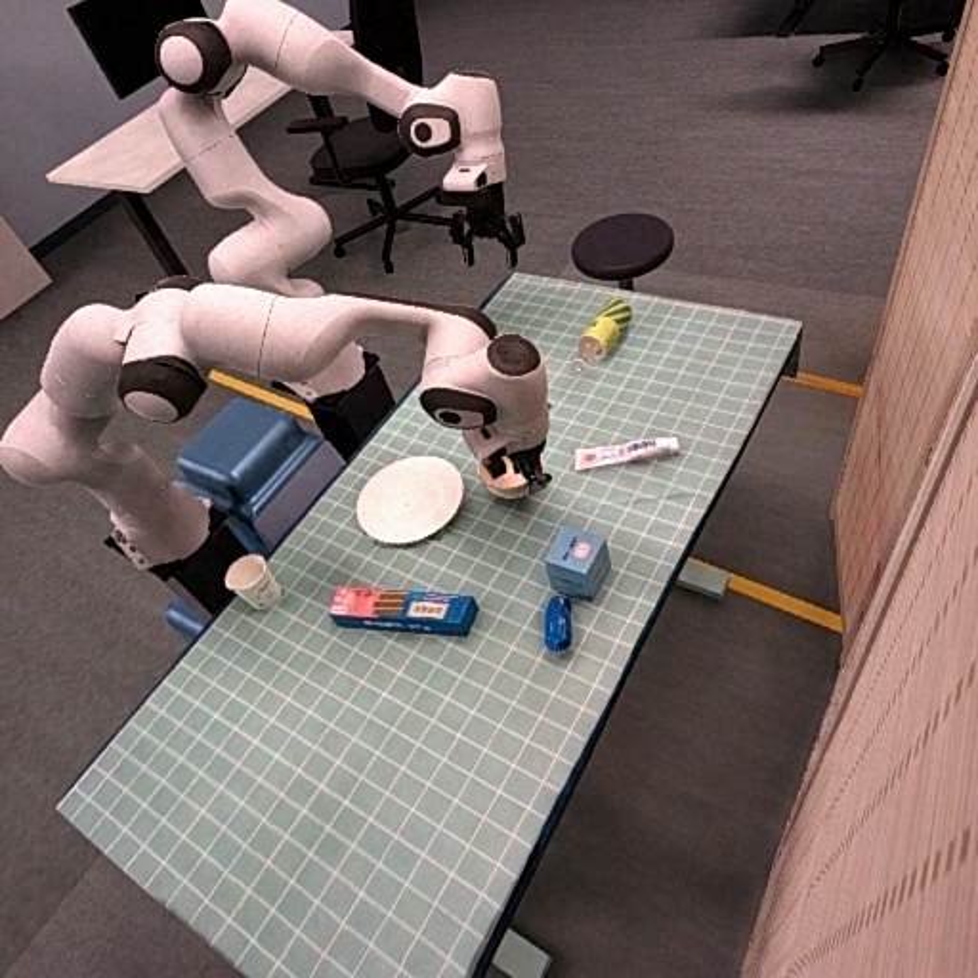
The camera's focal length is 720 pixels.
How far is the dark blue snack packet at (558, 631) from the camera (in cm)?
112.1
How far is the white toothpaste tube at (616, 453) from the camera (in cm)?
127.9
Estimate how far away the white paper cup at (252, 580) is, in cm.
126.3
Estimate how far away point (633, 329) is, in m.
1.54
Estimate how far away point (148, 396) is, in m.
0.93
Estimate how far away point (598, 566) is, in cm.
111.7
